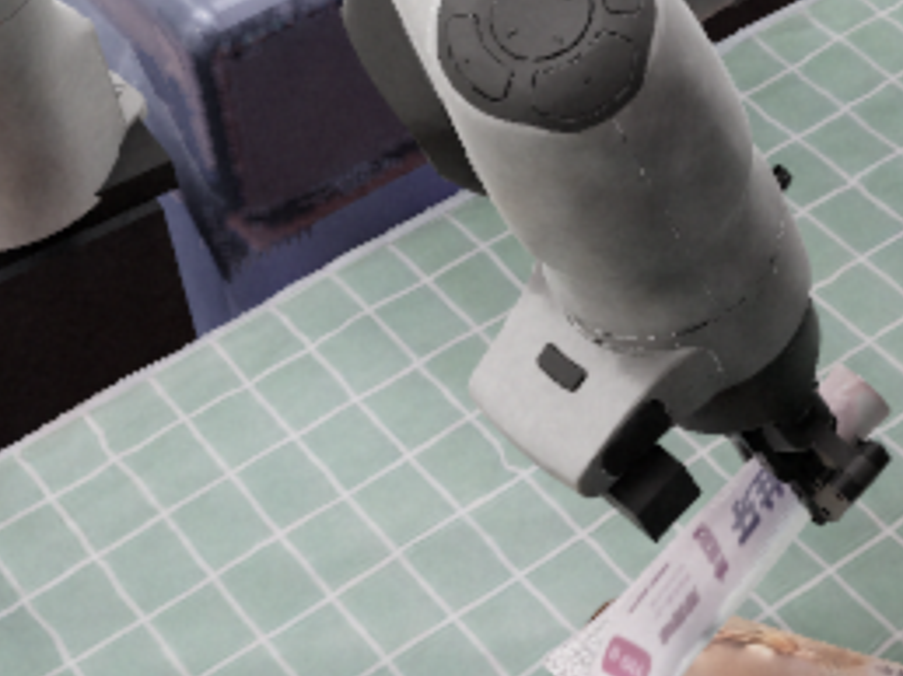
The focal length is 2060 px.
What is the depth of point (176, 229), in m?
1.444
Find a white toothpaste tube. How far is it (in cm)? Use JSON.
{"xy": [715, 544], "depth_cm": 87.4}
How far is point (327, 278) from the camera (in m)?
1.166
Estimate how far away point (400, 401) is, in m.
1.101
